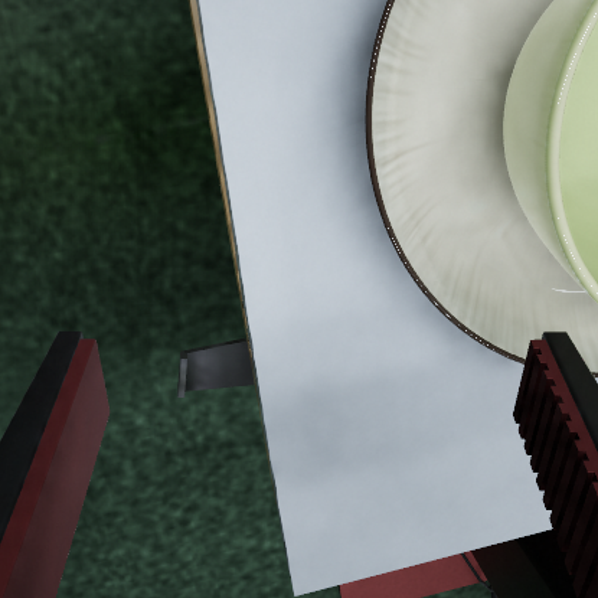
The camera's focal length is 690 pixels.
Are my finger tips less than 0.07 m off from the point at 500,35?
No.
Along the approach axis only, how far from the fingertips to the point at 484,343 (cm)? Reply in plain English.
Depth-wise, along the approach, the point at 484,343 lies in front of the fingers by 5.1 cm.
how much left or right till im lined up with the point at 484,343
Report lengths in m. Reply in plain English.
The left-right offset of the point at 484,343 with respect to the end effector is 0.058 m right.
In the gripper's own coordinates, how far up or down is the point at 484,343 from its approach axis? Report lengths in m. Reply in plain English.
The gripper's vertical error to the point at 484,343, expressed in its own frame, is 0.050 m down.
